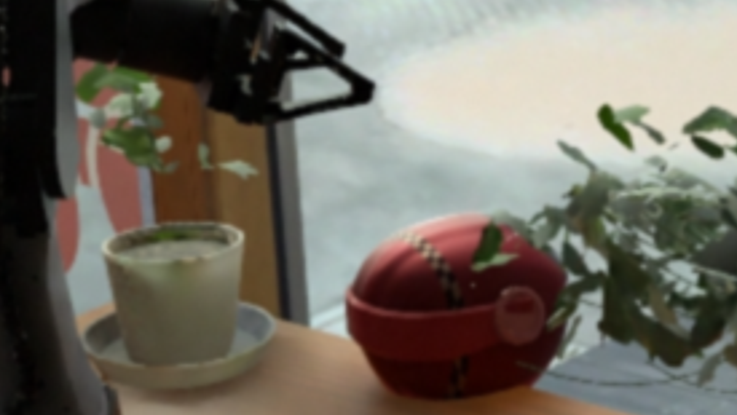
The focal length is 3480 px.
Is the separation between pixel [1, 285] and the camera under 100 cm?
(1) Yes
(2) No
(2) No
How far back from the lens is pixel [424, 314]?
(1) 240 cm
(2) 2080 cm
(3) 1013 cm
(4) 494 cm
(1) 240 cm
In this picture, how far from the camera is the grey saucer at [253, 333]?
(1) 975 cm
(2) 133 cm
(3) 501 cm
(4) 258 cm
(4) 258 cm
